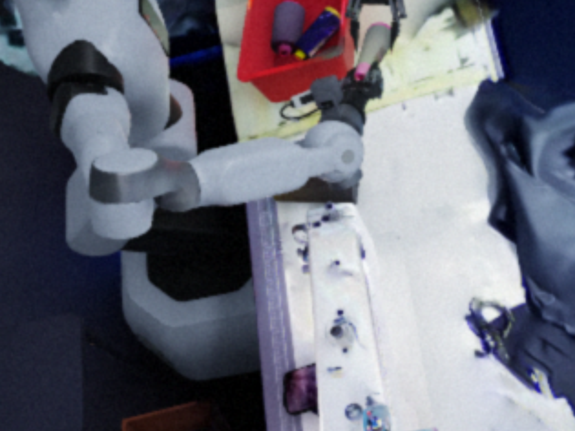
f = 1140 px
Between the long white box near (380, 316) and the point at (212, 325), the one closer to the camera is the long white box near (380, 316).
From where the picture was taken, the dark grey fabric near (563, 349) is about 1.98 m away.
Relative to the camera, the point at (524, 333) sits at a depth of 2.01 m.
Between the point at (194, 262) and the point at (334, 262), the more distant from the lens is the point at (194, 262).
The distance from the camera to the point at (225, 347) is 2.77 m.
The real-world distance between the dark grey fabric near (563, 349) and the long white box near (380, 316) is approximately 0.32 m.
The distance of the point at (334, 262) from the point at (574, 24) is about 0.75 m.
